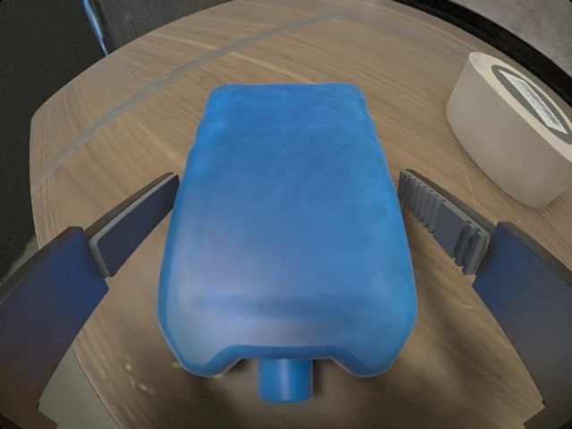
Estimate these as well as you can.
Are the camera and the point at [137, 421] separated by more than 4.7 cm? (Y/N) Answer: Y
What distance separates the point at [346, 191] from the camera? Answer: 8 cm
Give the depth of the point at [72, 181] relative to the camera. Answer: 12 cm
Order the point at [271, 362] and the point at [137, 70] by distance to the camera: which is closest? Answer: the point at [271, 362]
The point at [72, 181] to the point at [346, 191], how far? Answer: 17 cm
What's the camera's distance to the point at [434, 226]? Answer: 7 cm
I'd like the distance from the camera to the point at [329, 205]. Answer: 8 cm
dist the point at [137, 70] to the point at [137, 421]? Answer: 29 cm
